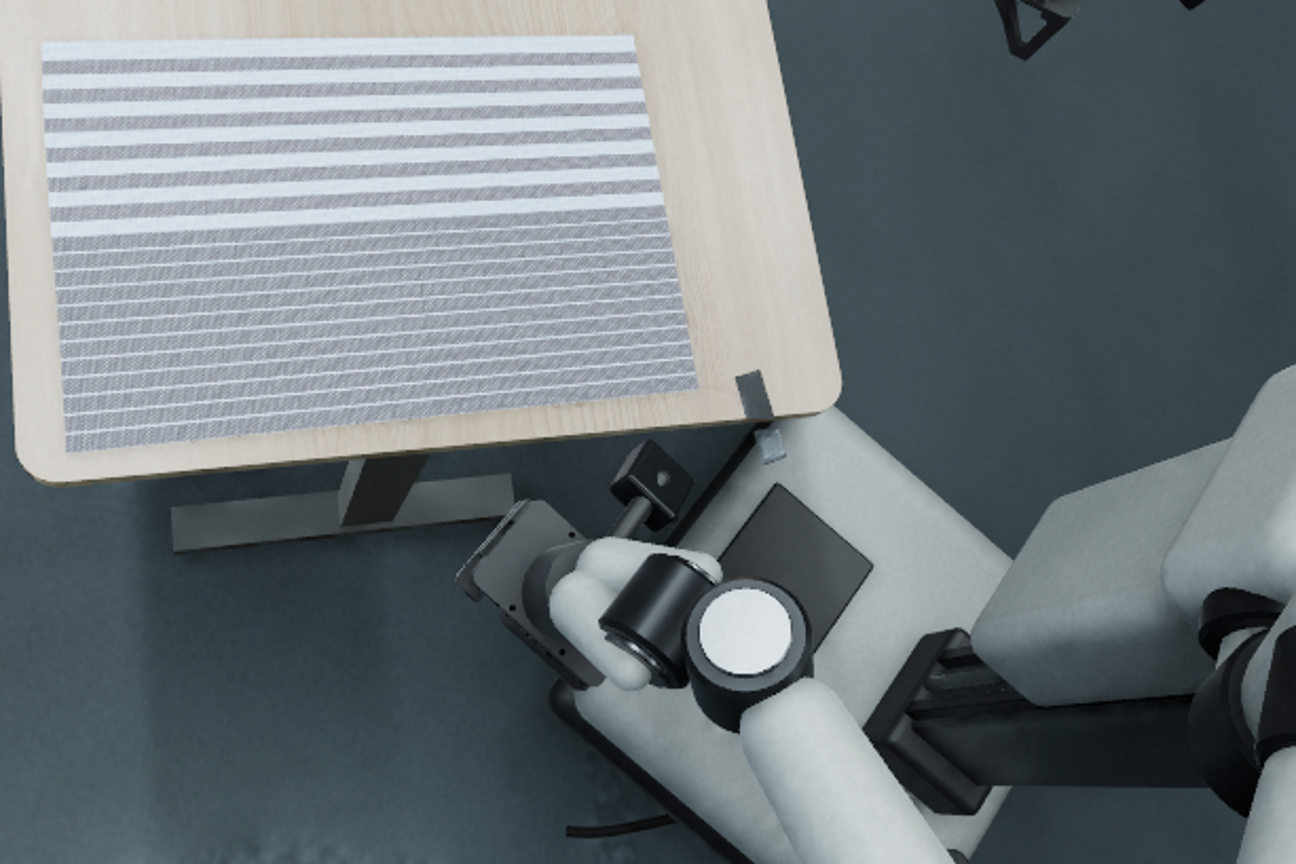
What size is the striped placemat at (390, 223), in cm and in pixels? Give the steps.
Physical size ≈ 44.4 cm
Endpoints: (52, 247), (663, 205)
Apparent size = √((663 - 52)² + (247 - 205)²) = 612 px
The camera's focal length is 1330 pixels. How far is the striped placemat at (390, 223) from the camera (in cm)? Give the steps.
Distance = focal length · physical size / apparent size = 1330 · 44.4 / 612 = 96.5 cm
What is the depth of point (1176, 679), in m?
0.892
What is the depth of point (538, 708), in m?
1.579
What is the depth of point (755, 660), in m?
0.634
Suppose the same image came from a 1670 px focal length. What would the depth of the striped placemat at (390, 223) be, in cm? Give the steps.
Distance = focal length · physical size / apparent size = 1670 · 44.4 / 612 = 121.2 cm
